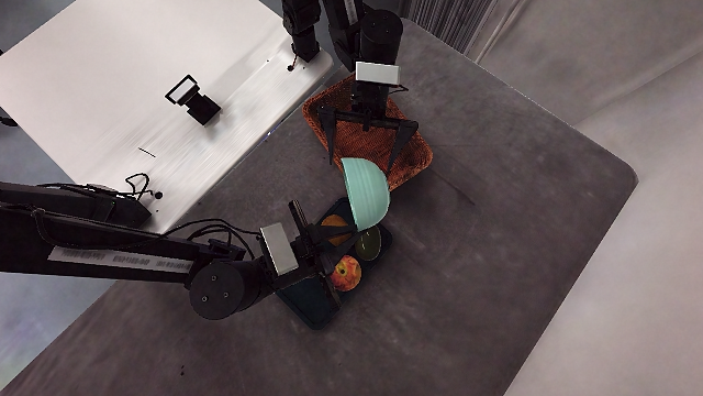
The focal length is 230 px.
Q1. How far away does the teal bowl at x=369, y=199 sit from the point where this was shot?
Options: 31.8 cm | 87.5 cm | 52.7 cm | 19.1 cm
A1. 31.8 cm

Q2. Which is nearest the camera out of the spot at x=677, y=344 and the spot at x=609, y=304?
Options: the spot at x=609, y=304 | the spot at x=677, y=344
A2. the spot at x=677, y=344

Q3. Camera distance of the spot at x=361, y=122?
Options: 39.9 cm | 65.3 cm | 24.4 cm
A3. 39.9 cm

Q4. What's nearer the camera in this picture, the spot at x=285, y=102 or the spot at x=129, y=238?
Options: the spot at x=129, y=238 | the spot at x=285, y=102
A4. the spot at x=129, y=238

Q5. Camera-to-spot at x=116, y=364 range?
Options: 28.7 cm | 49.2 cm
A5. 49.2 cm

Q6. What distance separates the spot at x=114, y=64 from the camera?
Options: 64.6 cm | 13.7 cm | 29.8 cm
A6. 64.6 cm

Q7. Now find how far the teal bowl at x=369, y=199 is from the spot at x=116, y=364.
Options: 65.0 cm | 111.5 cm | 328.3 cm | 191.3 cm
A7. 65.0 cm

